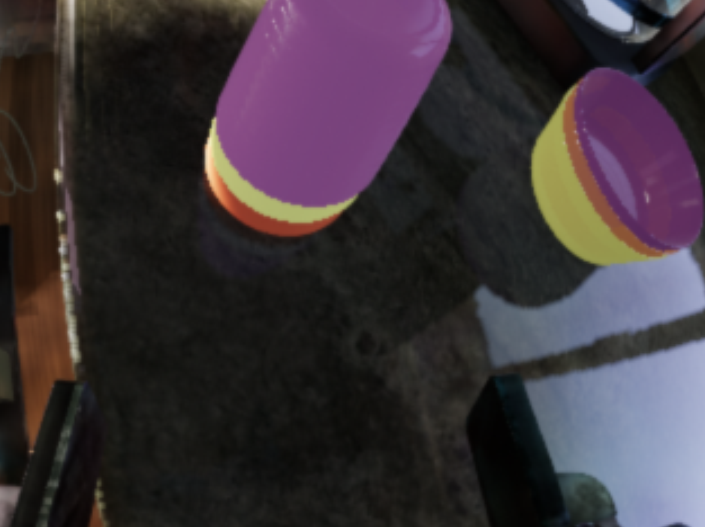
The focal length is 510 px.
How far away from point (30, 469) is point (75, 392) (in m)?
0.02

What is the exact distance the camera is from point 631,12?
306 mm

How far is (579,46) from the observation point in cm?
32.5

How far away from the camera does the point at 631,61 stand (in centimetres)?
34.8

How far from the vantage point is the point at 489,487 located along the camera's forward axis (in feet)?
0.34

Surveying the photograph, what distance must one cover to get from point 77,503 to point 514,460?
8.6 cm

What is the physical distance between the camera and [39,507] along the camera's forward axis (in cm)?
7.1

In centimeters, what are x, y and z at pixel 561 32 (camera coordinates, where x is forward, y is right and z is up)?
(33.0, 16.3, 16.3)

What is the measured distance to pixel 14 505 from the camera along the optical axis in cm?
7.2

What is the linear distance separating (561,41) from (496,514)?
342mm

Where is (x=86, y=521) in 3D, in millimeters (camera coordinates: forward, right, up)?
(87, -52, -57)

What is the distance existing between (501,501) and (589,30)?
1.183 feet

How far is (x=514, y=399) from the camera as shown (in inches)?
4.04

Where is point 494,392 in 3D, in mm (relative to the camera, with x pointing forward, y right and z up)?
(106, 31, -28)

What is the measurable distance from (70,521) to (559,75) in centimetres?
39.0

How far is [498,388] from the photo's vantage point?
104mm

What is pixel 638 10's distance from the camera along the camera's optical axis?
30.2 centimetres
